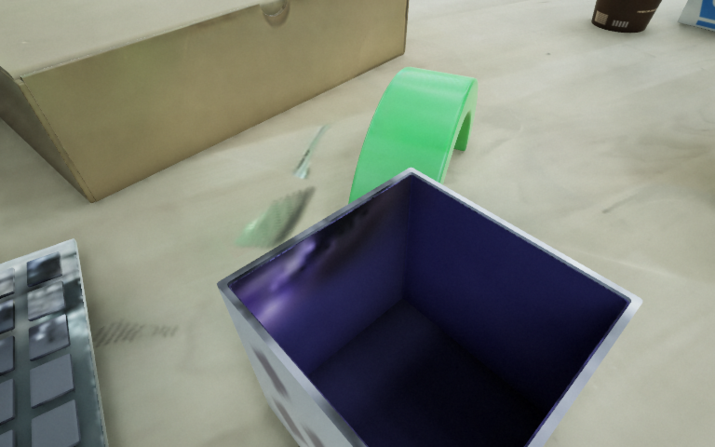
The z-distance from the camera to the surface at (127, 130) is 24.5 centimeters.
Straight-line distance, the surface at (363, 6) to the surface at (289, 221): 21.9 centimeters.
The distance from the camera to the surface at (533, 181) is 26.6 centimeters.
The 3D distance between the surface at (502, 239) and the surface at (127, 130) comes to 22.8 centimeters.
For the surface at (289, 221) versus the surface at (502, 239), the deeper object is the surface at (289, 221).
From the lens, the surface at (363, 6) is about 34.6 centimeters away.
Relative to the camera, the surface at (275, 291) sits at a depth of 12.4 centimeters.
